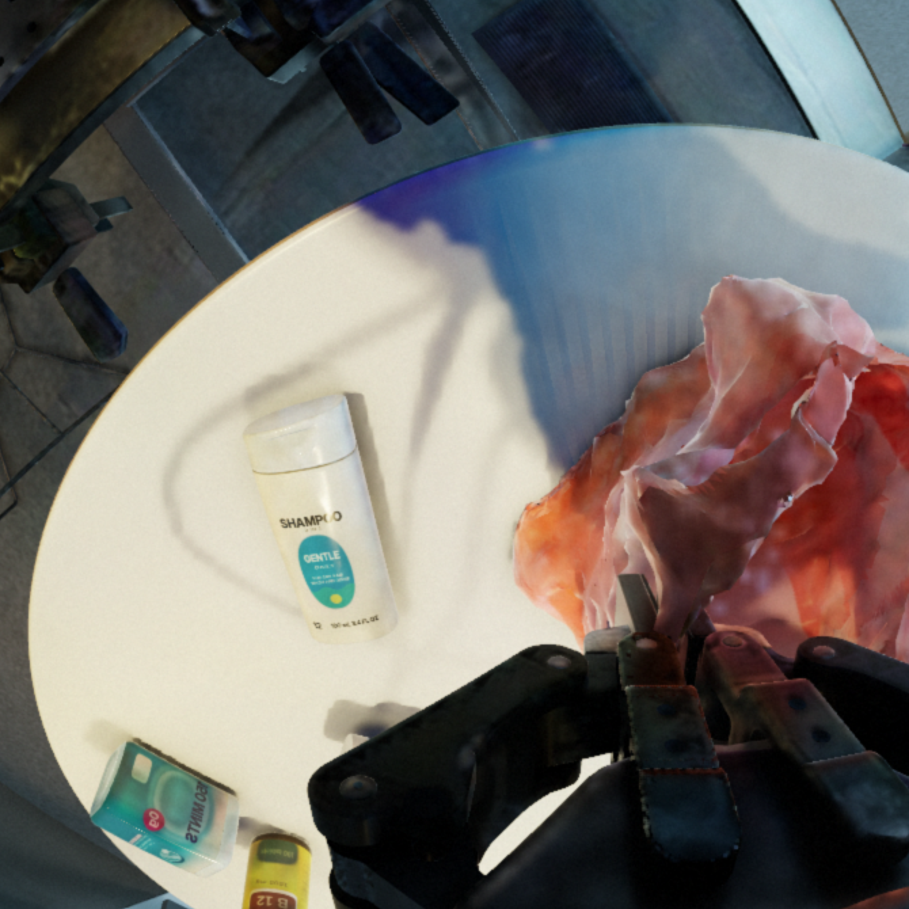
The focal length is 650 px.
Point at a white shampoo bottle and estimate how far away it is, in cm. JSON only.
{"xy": [342, 517], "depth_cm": 26.1}
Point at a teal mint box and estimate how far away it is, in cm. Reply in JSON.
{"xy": [144, 814], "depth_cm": 32.0}
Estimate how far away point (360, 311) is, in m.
0.246
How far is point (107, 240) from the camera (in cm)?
112.8
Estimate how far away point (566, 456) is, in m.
0.291
